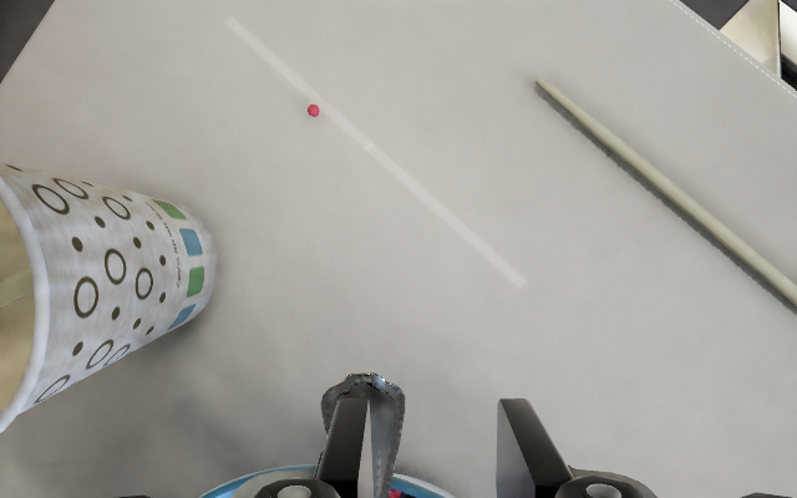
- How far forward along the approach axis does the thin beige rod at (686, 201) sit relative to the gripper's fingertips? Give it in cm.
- 10.0 centimeters
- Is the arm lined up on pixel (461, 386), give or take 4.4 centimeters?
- yes
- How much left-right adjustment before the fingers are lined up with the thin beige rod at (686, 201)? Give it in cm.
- 9.5 centimeters to the right
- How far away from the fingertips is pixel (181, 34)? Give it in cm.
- 21.9 centimeters
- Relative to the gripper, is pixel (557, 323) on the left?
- no
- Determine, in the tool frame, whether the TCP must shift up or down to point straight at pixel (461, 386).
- down
